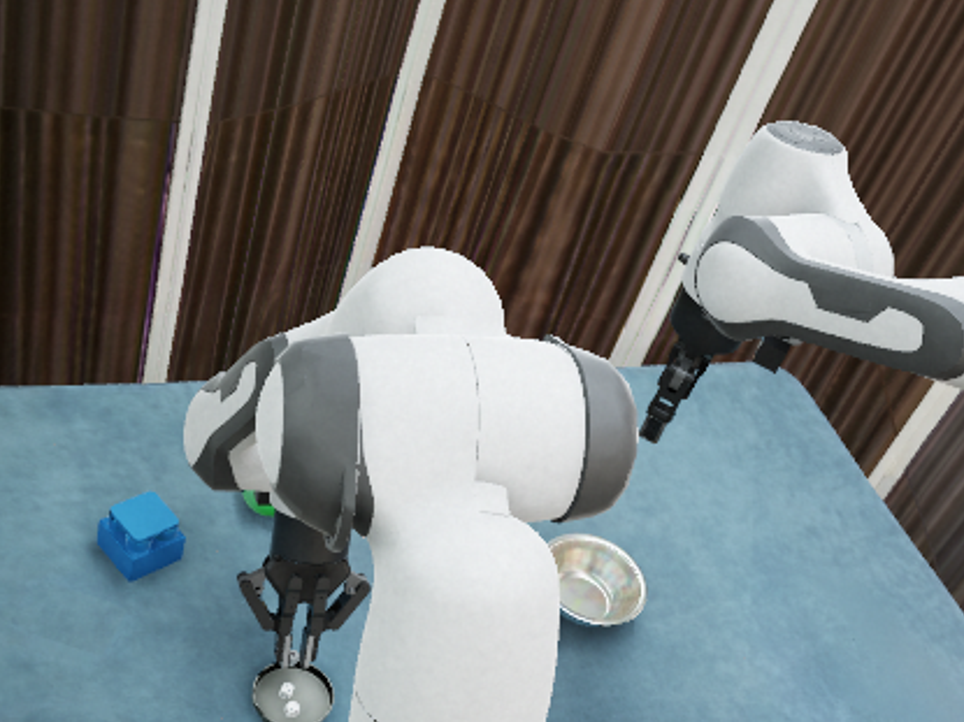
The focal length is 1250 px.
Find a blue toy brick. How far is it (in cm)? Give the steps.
Position in the image: (142, 530)
Endpoints: (105, 551), (178, 518)
Span in pixels = √((178 - 105)² + (551 - 518)²) = 80 px
Physical span ≈ 8.5 cm
Depth = focal length · physical span / span in pixels = 1250 · 8.5 / 80 = 132.8 cm
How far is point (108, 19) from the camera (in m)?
1.45
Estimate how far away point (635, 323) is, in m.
2.05
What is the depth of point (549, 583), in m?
0.66
